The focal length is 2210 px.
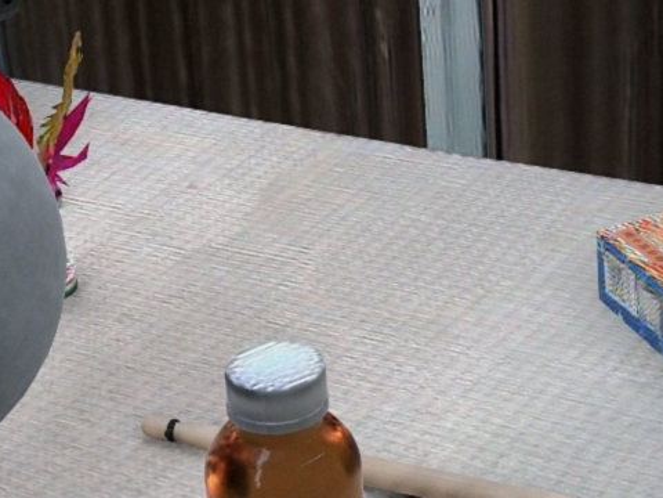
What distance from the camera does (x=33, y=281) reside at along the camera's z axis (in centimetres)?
58.2

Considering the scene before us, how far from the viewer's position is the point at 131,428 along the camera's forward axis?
1.155 meters

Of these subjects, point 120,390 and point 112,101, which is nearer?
point 120,390

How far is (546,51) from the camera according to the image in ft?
4.997

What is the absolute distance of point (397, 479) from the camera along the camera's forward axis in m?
1.081

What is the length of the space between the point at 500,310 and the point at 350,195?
17.5 cm

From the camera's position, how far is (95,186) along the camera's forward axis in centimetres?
141.6

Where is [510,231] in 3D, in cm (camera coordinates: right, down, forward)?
(10.7, -1.0, 131.9)

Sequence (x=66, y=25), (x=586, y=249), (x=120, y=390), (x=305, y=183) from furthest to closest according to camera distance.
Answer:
(x=66, y=25), (x=305, y=183), (x=586, y=249), (x=120, y=390)

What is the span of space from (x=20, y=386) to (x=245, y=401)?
26.5 centimetres

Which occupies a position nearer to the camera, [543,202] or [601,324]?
[601,324]

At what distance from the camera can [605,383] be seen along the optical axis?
1.164m

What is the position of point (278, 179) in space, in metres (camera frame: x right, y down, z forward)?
(-0.034, -0.044, 1.406)

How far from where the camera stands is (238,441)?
86.9 cm

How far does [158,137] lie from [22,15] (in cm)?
37.4

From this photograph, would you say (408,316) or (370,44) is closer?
(408,316)

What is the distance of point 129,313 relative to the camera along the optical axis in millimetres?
1264

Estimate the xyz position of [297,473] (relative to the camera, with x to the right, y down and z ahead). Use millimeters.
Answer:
(-13, 87, 857)

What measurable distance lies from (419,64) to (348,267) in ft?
1.008

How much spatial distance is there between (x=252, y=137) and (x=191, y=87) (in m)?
0.266

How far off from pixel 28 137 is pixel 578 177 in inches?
13.80

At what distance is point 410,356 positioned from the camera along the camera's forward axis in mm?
1202

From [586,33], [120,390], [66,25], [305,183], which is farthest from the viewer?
[66,25]
